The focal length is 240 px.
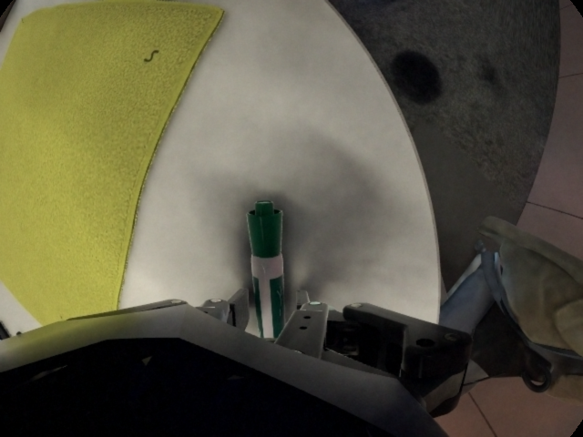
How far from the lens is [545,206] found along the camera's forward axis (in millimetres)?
715

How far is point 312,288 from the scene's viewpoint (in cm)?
14.9

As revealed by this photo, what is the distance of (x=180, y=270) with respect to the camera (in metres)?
0.148

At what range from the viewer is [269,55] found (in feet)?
0.385

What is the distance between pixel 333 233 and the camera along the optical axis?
0.141 metres

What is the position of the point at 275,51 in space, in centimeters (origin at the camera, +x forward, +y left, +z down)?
(11.7, 0.9, -9.6)

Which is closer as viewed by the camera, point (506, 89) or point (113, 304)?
point (113, 304)

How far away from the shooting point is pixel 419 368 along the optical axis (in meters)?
0.050

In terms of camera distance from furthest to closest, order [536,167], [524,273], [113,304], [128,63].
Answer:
[536,167] > [524,273] > [113,304] > [128,63]

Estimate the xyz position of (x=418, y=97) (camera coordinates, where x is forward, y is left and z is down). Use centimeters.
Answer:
(76.8, -48.6, -46.2)

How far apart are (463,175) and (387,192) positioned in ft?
3.192

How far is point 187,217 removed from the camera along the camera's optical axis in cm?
13.9

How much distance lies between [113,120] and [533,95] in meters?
1.638

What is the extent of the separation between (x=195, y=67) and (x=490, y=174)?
3.897 feet

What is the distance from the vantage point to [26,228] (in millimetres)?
140

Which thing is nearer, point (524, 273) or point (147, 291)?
point (147, 291)

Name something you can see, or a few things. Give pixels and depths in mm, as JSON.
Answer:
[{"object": "green marker", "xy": [271, 306], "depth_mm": 132}]

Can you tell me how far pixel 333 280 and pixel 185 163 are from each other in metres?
0.115
